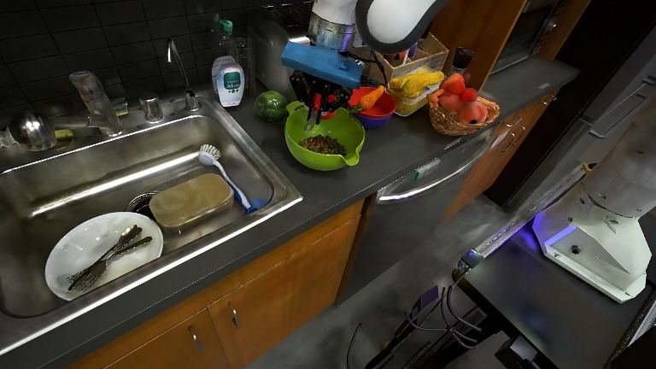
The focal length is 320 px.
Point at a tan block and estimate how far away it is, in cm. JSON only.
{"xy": [207, 194], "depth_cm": 81.0}
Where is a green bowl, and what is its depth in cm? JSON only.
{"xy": [345, 131], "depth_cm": 82.9}
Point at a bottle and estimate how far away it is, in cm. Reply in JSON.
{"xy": [234, 87], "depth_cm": 84.5}
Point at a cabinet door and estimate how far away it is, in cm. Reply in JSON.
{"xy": [252, 321], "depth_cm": 90.3}
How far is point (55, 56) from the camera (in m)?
0.731
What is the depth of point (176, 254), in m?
0.583
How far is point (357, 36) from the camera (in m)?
0.560
